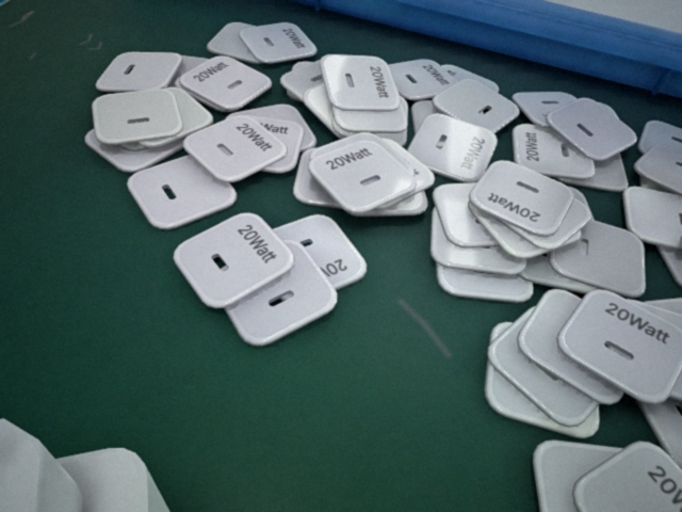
The surface at column 403, row 478 has a depth from the camera of 5.3 inches.
The distance from the camera to the face plate at column 285, row 113 is 8.8 inches.
Comparing the surface at column 180, row 68 with the surface at column 369, row 456, the nearer to the camera is the surface at column 369, row 456.
Along the camera's viewing axis, the surface at column 557, row 67 is 10.8 inches out.
Relative to the camera, the surface at column 315, row 15 is deeper than the surface at column 234, row 414 by 5.7 inches.
The surface at column 208, row 356 appears at a camera distance of 6.0 inches.
